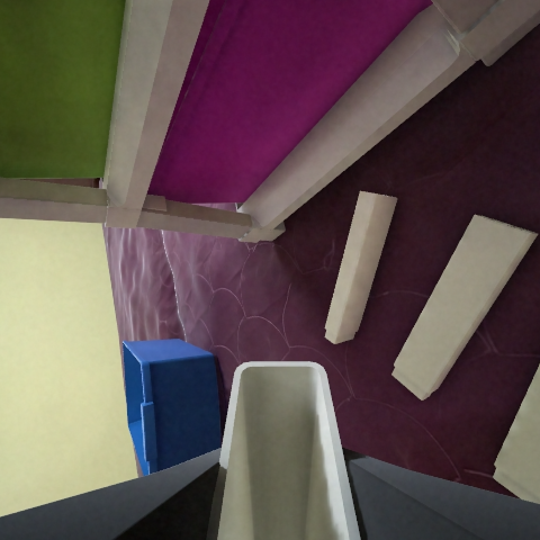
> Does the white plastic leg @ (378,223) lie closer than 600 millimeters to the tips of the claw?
yep
